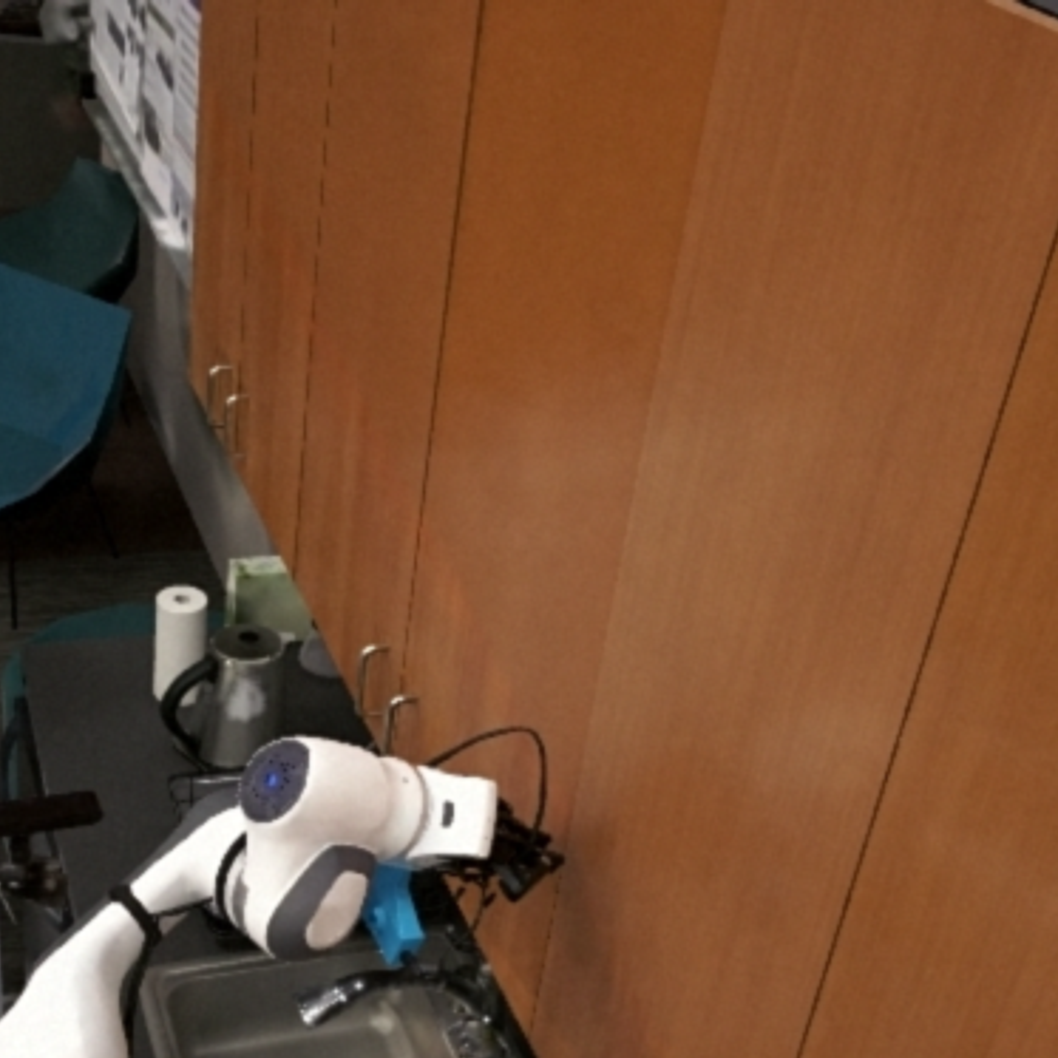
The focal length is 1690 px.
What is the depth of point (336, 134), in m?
2.011
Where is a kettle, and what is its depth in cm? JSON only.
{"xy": [256, 685], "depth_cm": 273.7}
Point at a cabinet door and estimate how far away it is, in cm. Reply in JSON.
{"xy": [290, 86], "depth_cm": 217.0}
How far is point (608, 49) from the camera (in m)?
1.334
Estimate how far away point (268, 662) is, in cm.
272.7
